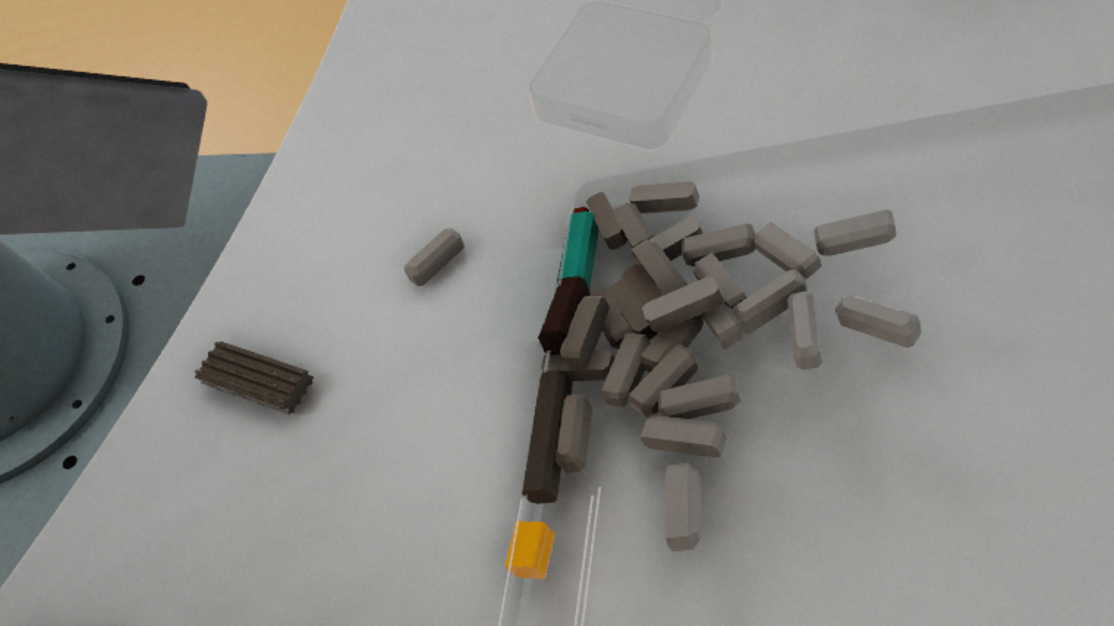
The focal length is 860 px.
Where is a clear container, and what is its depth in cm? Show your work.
Location: (582, 82)
Opposite edges: (549, 54), (695, 92)
Span in the image = √((695 − 549)² + (92 − 54)²) = 151 px
Real span ≈ 5.6 cm
Depth = focal length × real span ÷ span in the image = 860 × 5.6 ÷ 151 = 31.9 cm
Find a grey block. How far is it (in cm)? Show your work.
Location: (653, 351)
Opposite edges: (640, 360), (703, 319)
Span in the image = √((703 − 640)² + (360 − 319)²) = 75 px
Real span ≈ 2.1 cm
Depth = focal length × real span ÷ span in the image = 860 × 2.1 ÷ 75 = 24.1 cm
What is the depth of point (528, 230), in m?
0.29
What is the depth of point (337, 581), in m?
0.24
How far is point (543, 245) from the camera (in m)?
0.28
